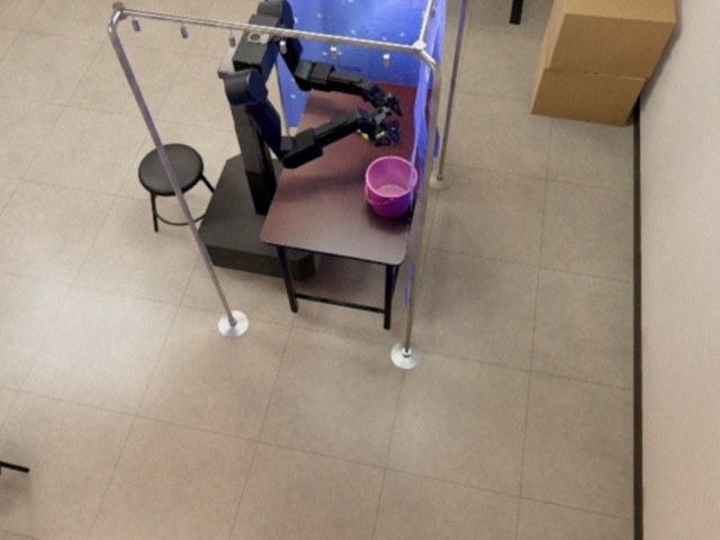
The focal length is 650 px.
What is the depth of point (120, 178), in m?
3.81
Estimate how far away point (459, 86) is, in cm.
414.6
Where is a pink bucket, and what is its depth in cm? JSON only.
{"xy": [389, 189], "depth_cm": 278.2}
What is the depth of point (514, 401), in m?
3.09
